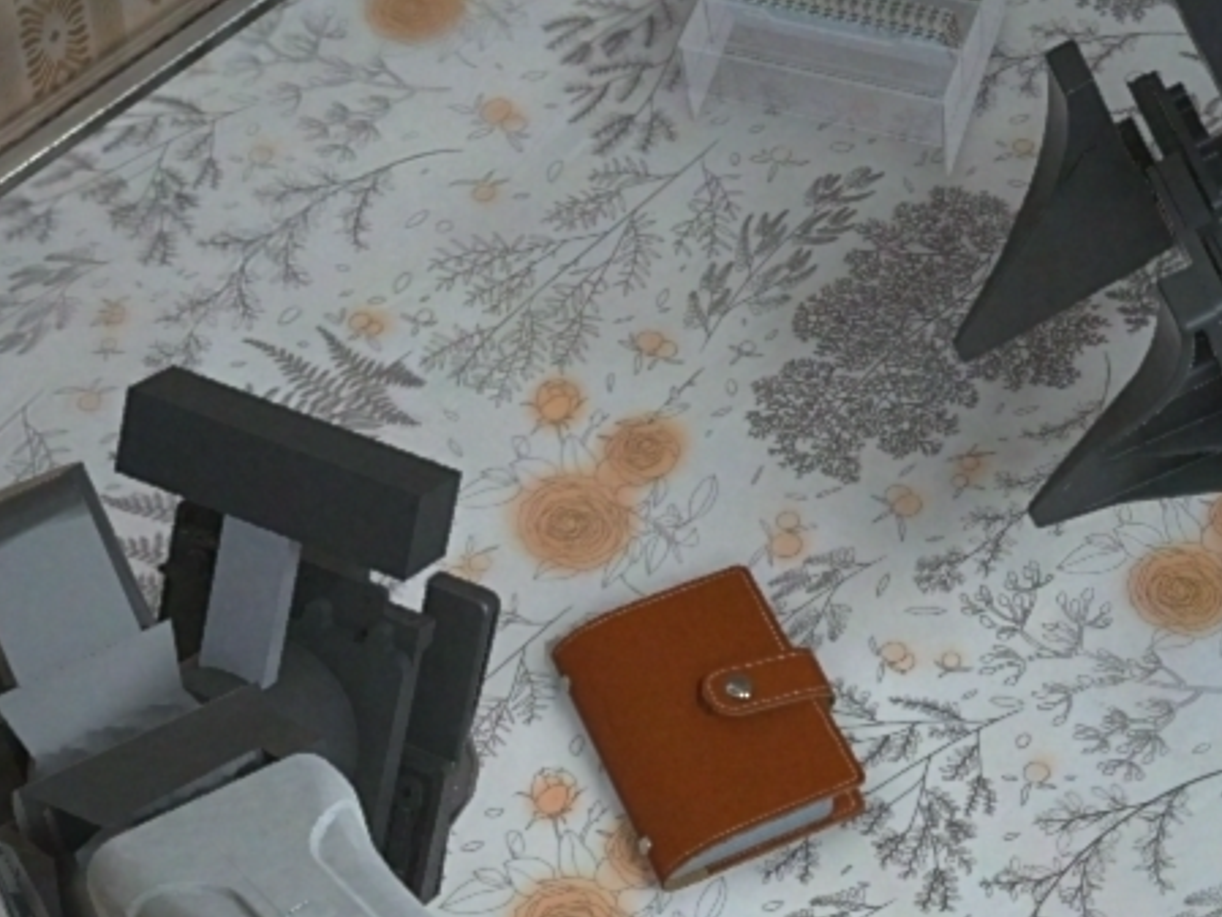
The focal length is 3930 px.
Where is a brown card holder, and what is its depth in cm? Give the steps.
Pixel: (738, 703)
Opposite edges: (607, 774), (821, 670)
Size in pixels = sqrt((821 - 607)^2 + (774 - 670)^2) = 238 px
Real size: about 8.2 cm
Depth = focal length * real size / size in pixels = 3930 * 8.2 / 238 = 135.4 cm
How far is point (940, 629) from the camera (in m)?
1.392
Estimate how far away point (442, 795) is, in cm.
111.3
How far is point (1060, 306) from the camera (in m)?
1.299
